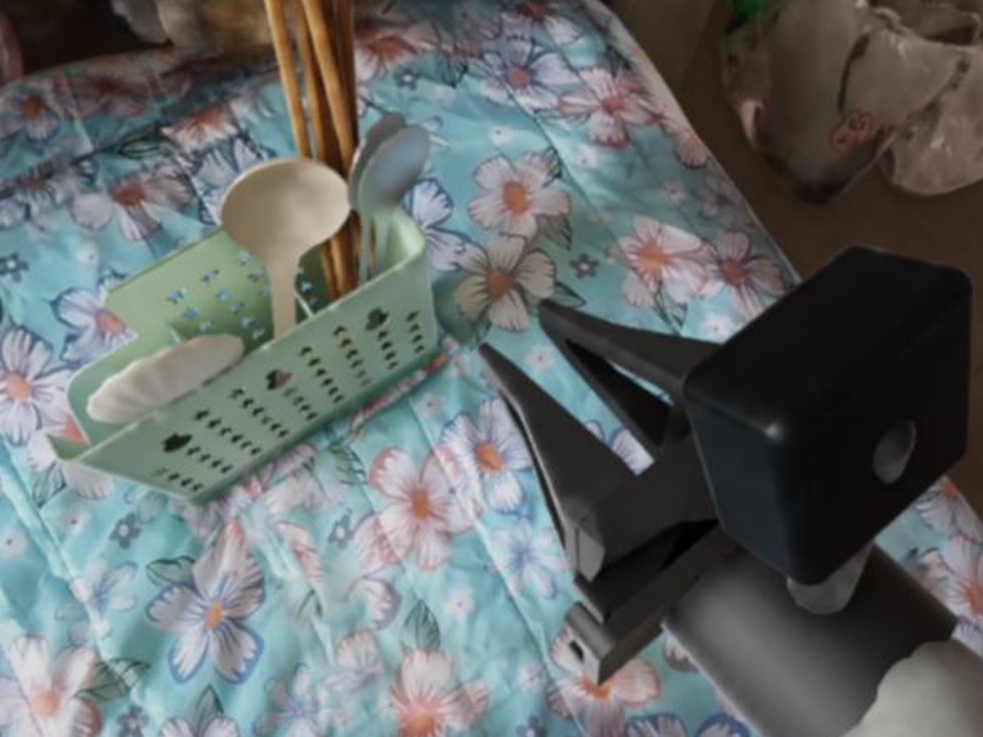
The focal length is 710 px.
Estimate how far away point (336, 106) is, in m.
0.299
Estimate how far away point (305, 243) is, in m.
0.358
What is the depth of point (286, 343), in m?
0.330
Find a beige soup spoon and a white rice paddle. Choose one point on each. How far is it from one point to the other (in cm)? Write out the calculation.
Beige soup spoon: at (311, 196), depth: about 33.8 cm
White rice paddle: at (141, 398), depth: about 29.4 cm
Offset in the image plane: about 11.5 cm
Depth offset = 33.8 - 29.4 = 4.4 cm
Distance = sqrt(offset in the image plane^2 + depth offset^2) = sqrt(11.5^2 + 4.4^2) = 12.3 cm
